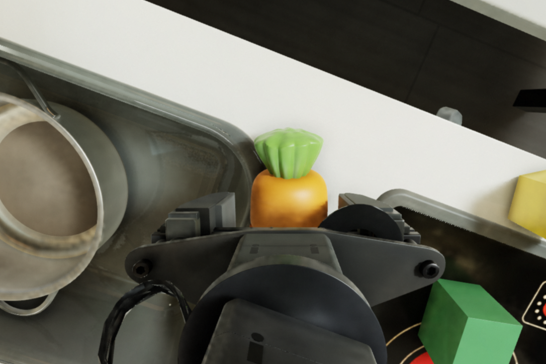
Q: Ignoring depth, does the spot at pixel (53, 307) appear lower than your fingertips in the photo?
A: Yes
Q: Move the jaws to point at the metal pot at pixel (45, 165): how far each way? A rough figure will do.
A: Left by 17 cm, up by 2 cm
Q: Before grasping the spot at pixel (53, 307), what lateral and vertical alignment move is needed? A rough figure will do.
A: Left by 16 cm, down by 8 cm
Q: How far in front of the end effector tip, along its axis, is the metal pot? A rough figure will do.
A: 7 cm
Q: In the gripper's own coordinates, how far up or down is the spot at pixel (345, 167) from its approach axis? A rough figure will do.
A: Up by 2 cm
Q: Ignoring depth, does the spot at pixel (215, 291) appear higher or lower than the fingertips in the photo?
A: Lower
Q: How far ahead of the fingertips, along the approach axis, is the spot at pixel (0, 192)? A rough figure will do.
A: 7 cm
